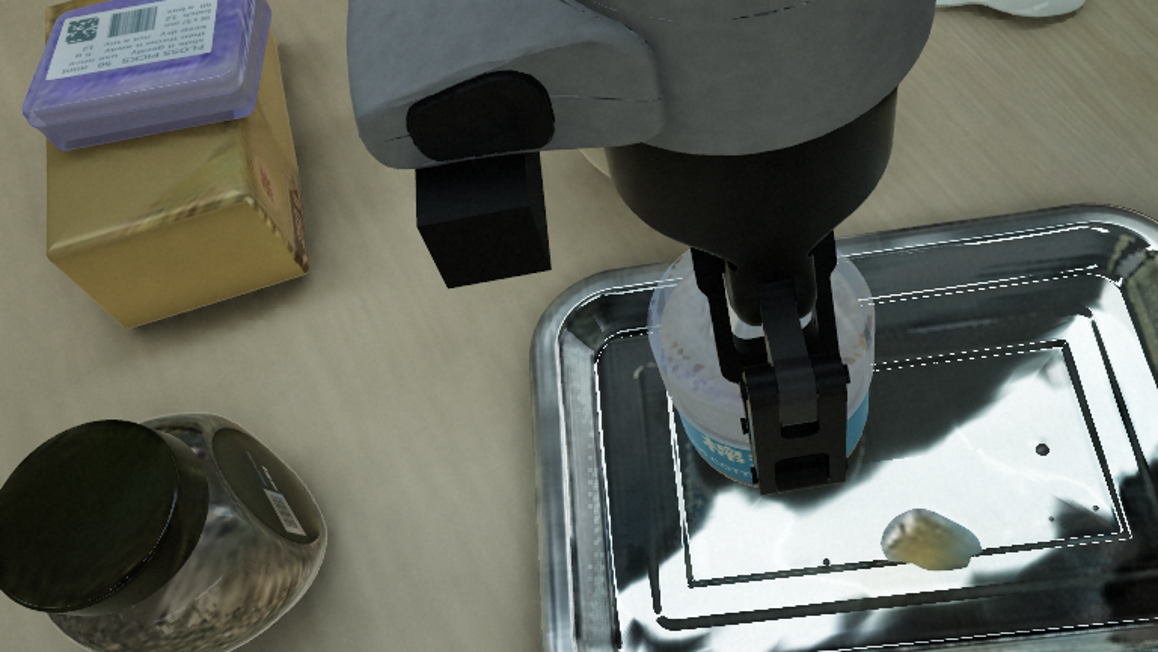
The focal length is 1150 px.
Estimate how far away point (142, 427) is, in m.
0.391
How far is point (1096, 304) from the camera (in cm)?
45.6
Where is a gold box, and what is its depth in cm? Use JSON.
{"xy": [136, 230], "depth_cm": 47.6}
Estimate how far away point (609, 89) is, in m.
0.229
